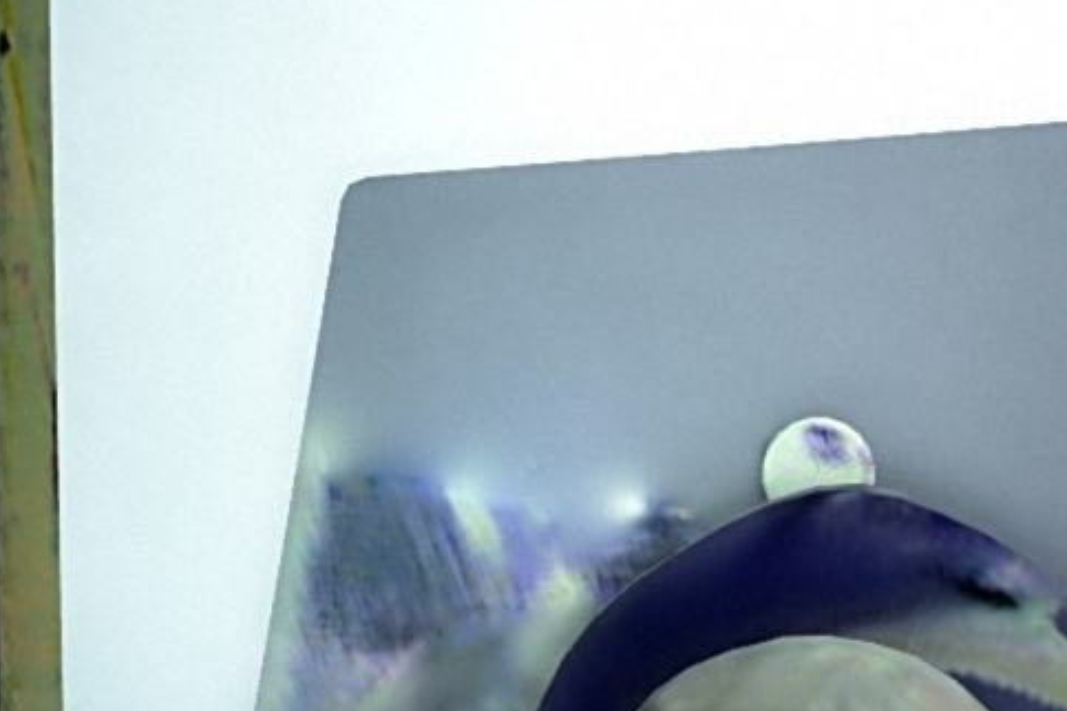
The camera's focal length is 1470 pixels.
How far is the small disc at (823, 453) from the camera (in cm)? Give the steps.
Real size ≈ 1.9 cm
Opposite edges: (764, 462), (867, 447)
Size in the image = √((867 − 764)² + (462 − 447)²) = 104 px
Depth = focal length × real size ÷ size in the image = 1470 × 1.9 ÷ 104 = 26.9 cm
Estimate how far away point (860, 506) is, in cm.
25.0
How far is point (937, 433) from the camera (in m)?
0.270
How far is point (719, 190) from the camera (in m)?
0.277
